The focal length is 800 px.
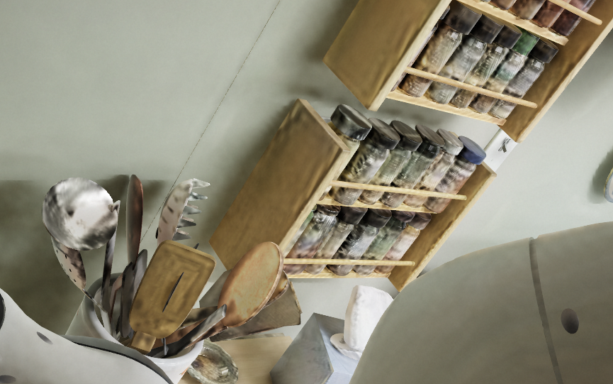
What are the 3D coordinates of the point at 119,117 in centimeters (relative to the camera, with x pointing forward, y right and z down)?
(81.0, -19.0, -7.6)

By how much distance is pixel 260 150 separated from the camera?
0.961 metres

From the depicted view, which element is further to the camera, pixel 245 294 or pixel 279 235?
pixel 279 235

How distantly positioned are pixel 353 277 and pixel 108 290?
0.384 meters

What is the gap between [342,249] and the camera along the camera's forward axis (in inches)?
43.00

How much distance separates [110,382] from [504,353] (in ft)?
0.704

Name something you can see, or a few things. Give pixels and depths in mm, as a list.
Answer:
- pasta server (167,221): 861 mm
- metal ladle (92,228): 781 mm
- wooden spatula (201,267): 778 mm
- metal utensil (212,319): 829 mm

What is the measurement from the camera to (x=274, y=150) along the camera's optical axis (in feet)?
3.115

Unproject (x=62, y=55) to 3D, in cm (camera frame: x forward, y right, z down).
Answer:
(72.5, -22.1, -12.4)

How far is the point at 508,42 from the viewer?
0.950 meters

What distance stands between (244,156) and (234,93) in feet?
0.338

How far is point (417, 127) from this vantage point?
1.022 m

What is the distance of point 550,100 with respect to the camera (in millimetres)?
1045

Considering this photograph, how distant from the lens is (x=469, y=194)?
1.119m

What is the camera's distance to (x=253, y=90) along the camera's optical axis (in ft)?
2.907

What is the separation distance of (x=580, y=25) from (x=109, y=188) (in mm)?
619

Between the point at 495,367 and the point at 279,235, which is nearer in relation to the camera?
the point at 495,367

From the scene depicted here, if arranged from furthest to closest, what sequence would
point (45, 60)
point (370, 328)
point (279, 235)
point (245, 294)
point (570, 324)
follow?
point (370, 328) > point (279, 235) > point (245, 294) > point (45, 60) > point (570, 324)
